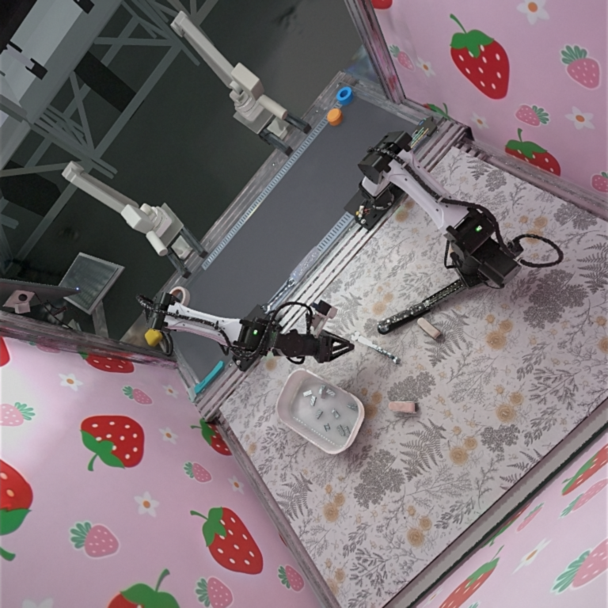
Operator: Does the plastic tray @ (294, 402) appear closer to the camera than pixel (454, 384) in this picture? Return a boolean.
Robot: false
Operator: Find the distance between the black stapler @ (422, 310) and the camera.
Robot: about 1048 mm
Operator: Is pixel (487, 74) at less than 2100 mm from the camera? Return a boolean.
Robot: true
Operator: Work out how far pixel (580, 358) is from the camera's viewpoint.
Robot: about 867 mm
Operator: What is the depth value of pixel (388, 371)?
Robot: about 1066 mm
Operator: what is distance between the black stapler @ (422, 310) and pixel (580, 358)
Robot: about 362 mm
